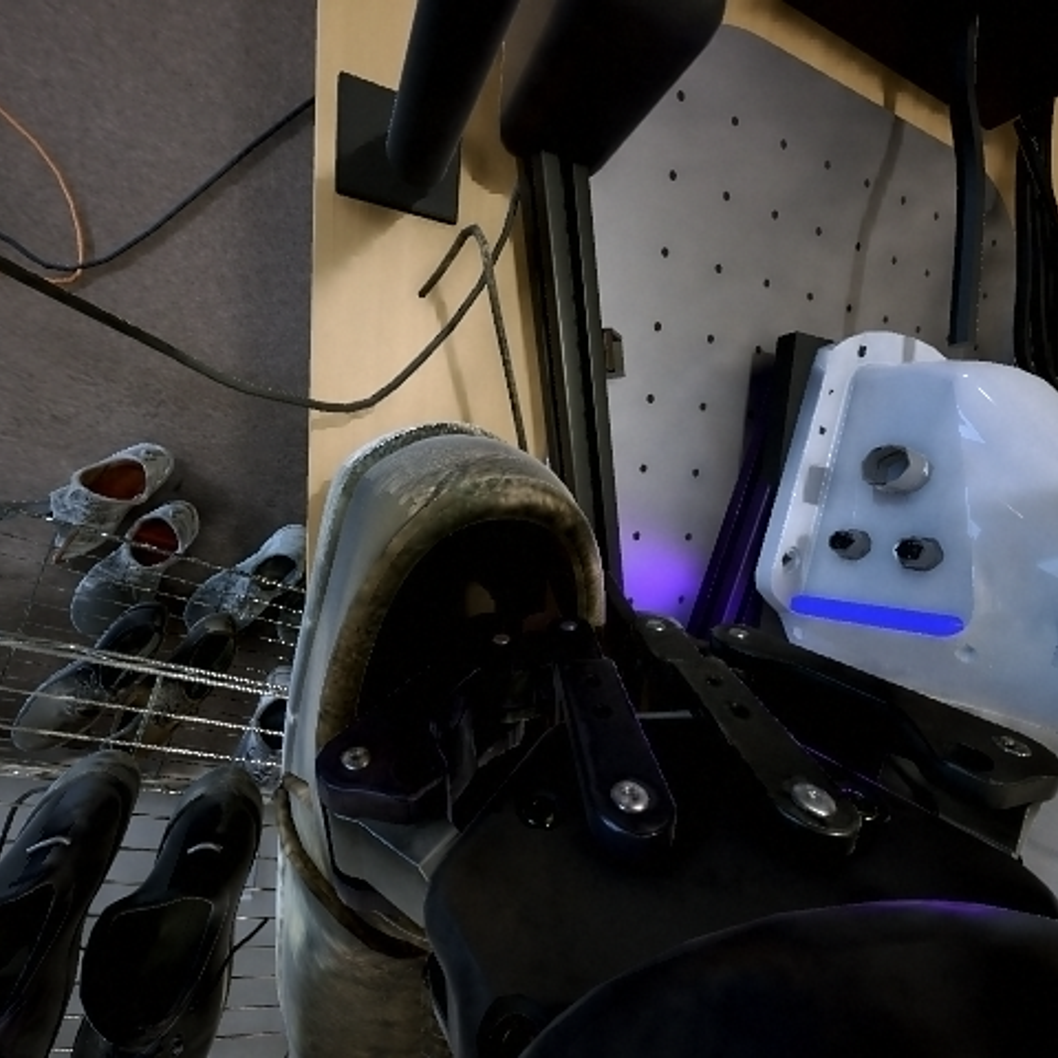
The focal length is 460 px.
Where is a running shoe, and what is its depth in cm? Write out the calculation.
Pixel: (126, 470)
Edge pixels: (95, 463), (132, 508)
Size in pixels = √((132 - 95)² + (508 - 463)²) = 58 px
Actual size ≈ 9.5 cm
Depth = focal length × actual size / size in pixels = 460 × 9.5 / 58 = 75.3 cm
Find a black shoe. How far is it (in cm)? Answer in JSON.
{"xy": [212, 838], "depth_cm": 34.6}
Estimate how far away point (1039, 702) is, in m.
0.204
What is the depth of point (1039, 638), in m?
0.196
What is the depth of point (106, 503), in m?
0.758
